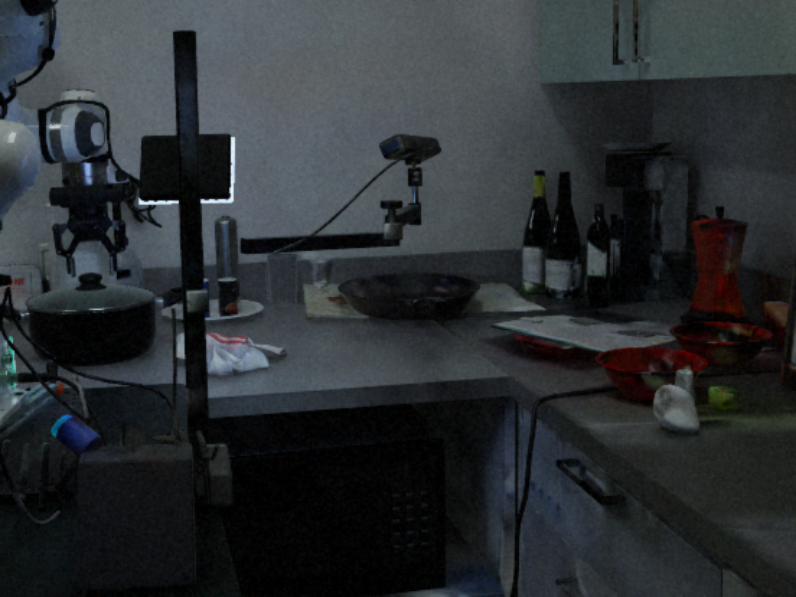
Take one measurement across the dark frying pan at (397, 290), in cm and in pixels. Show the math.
Real size: about 27.4 cm
Edge pixels: (345, 297), (472, 297)
Apparent size = 472 - 345 = 127 px
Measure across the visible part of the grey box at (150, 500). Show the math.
Real size: about 10.9 cm
Edge pixels: (78, 504), (193, 498)
Apparent size = sqrt((193 - 78)^2 + (504 - 498)^2) = 115 px
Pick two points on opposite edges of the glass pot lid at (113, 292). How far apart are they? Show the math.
Real size: about 20.2 cm
Edge pixels: (49, 292), (154, 292)
Apparent size = 154 - 49 = 105 px
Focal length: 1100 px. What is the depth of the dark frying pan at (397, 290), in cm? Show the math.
Distance from the camera = focal length * real size / apparent size = 1100 * 27.4 / 127 = 237.3 cm
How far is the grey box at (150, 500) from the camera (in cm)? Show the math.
Distance from the camera = focal length * real size / apparent size = 1100 * 10.9 / 115 = 104.3 cm
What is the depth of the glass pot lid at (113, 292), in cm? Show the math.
Distance from the camera = focal length * real size / apparent size = 1100 * 20.2 / 105 = 211.6 cm
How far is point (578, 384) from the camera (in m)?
1.818
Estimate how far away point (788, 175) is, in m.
2.139
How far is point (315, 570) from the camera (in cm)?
194.1
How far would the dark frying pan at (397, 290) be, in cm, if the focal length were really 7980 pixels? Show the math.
Distance from the camera = focal length * real size / apparent size = 7980 * 27.4 / 127 = 1721.7 cm
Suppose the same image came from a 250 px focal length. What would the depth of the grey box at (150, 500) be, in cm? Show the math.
Distance from the camera = focal length * real size / apparent size = 250 * 10.9 / 115 = 23.7 cm
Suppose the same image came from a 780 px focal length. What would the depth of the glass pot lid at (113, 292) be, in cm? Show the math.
Distance from the camera = focal length * real size / apparent size = 780 * 20.2 / 105 = 150.1 cm
